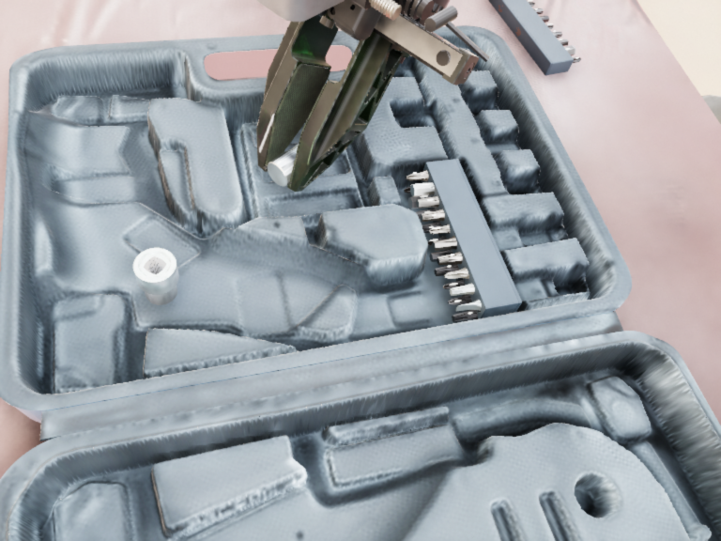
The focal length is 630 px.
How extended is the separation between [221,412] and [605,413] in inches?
6.06

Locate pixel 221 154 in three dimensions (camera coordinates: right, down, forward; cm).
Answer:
(-6.4, -5.3, 28.8)

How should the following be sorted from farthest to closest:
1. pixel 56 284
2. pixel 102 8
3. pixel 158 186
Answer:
pixel 102 8 > pixel 158 186 > pixel 56 284

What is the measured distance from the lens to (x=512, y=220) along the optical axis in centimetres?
29.1

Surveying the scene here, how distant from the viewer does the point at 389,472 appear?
0.759 ft

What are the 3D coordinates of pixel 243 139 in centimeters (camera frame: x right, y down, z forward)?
(-5.8, -6.5, 31.0)

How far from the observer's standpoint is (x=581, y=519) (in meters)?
0.22

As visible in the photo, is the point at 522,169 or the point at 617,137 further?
the point at 617,137

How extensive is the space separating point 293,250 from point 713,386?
19.5cm

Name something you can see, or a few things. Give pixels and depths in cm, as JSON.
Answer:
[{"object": "grey bit holder strip", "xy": [492, 292], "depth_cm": 26.3}]

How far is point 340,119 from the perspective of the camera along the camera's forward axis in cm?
25.9

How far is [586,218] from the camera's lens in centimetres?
29.0

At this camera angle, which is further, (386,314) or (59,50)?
(59,50)

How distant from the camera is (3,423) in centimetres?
22.9

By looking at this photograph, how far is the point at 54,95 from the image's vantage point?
1.026 feet

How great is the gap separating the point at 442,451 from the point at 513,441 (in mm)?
26

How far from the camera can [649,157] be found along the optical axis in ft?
1.16

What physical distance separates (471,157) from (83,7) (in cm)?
23.8
